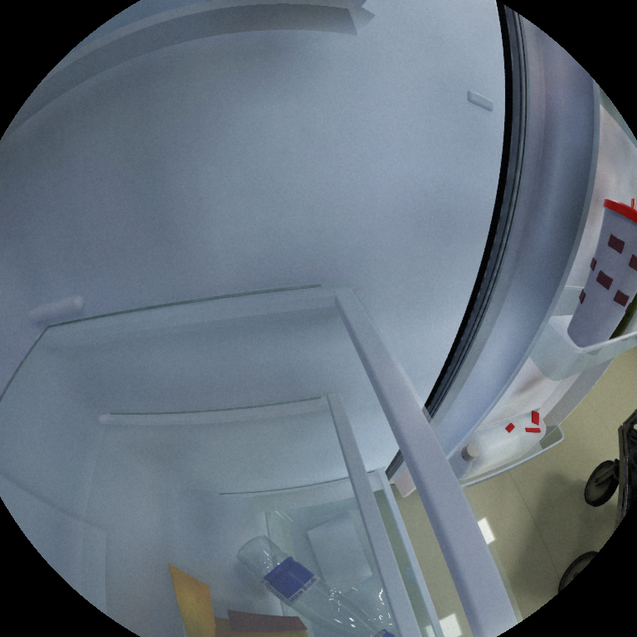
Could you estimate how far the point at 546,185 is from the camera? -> 0.139 metres
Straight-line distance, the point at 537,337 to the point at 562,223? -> 0.116 metres
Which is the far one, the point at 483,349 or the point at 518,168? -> The point at 483,349
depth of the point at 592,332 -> 0.188 metres
